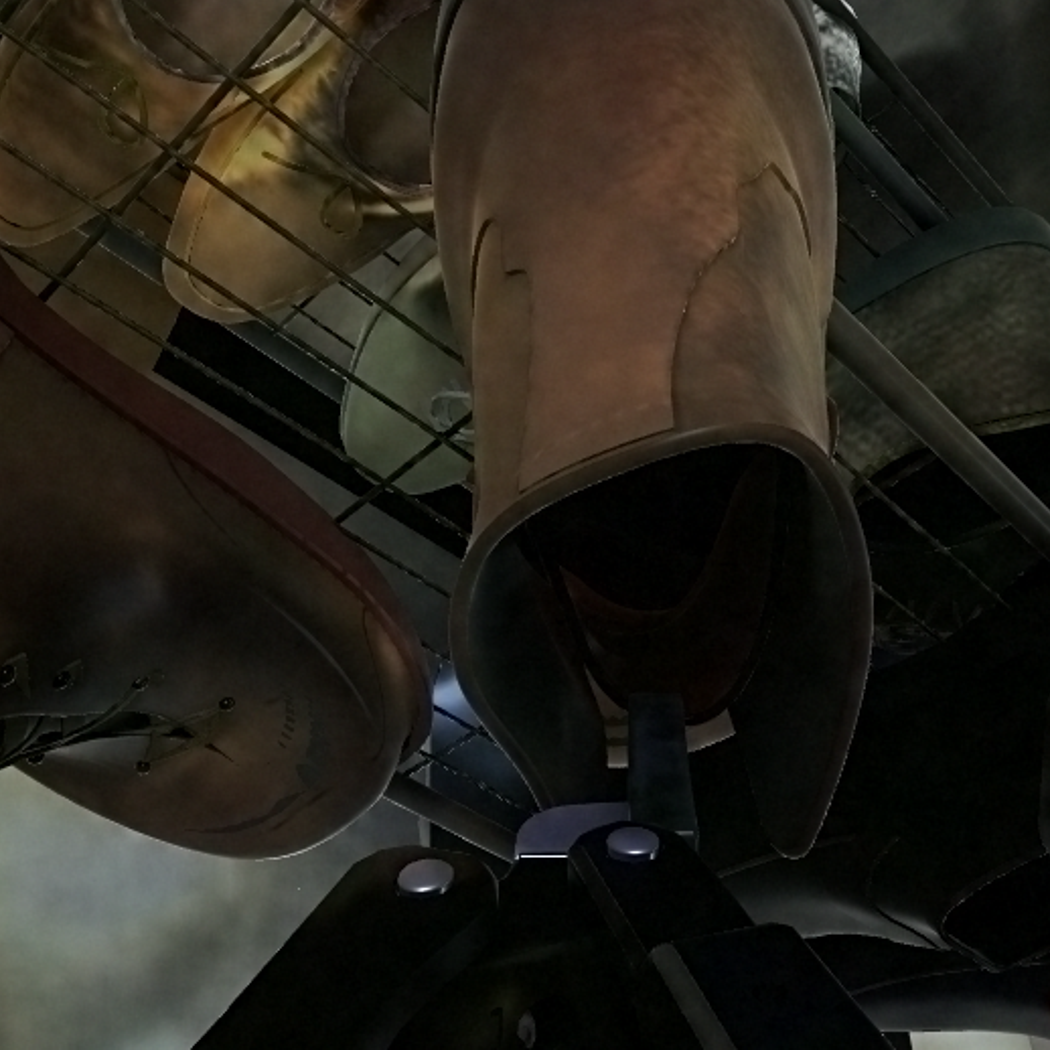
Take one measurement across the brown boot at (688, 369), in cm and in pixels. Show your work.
Physical span: about 6.6 cm
Endpoints: (466, 378), (824, 364)
Span in the image = sqrt((824 - 466)^2 + (378 - 364)^2) = 358 px
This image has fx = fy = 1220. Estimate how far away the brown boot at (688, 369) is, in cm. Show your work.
Distance from the camera = focal length * physical span / span in the image = 1220 * 6.6 / 358 = 22.5 cm
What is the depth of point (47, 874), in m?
0.64
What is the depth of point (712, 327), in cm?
16.7
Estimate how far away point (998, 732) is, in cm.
42.4
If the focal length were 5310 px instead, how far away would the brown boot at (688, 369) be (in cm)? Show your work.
Distance from the camera = focal length * physical span / span in the image = 5310 * 6.6 / 358 = 97.9 cm
